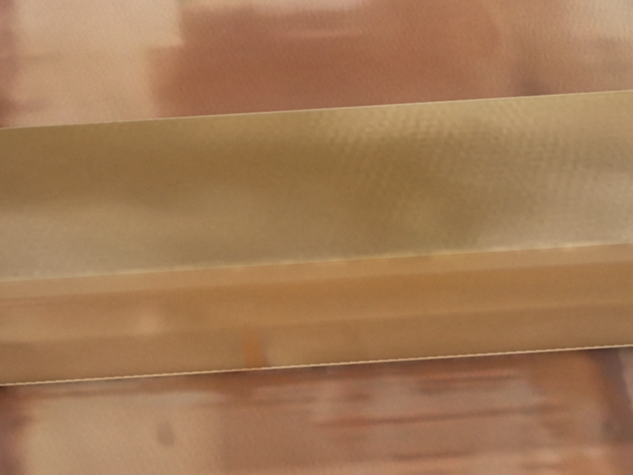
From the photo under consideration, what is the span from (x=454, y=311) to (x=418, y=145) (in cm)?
5.4

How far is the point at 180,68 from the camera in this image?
808 mm

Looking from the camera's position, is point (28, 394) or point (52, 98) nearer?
point (28, 394)

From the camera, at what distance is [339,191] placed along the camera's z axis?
0.70 meters

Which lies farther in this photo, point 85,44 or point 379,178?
point 85,44

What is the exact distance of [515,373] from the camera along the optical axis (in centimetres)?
71.6

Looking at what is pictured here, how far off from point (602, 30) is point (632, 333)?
15.0 centimetres

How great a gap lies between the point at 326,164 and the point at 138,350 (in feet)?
0.26

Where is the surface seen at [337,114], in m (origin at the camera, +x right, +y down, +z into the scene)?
(0.006, -0.038, 0.725)

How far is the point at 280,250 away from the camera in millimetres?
684

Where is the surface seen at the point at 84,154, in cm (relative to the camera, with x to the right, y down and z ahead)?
(-7.1, -2.5, 71.0)

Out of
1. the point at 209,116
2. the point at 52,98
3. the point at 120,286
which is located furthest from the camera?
the point at 52,98

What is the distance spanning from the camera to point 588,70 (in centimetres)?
81.3

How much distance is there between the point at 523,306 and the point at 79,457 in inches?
5.55

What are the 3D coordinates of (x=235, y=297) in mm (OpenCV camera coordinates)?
(-24, 18, 688)

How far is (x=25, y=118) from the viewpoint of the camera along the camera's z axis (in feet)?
2.59

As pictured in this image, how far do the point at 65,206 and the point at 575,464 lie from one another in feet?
0.56

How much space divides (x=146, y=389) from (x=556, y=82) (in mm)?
196

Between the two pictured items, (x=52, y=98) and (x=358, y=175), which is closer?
(x=358, y=175)

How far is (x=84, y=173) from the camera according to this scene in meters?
0.70

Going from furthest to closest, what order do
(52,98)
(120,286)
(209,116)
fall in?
1. (52,98)
2. (209,116)
3. (120,286)

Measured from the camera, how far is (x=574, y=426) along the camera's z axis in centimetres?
70.2

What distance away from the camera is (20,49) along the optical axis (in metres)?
0.81
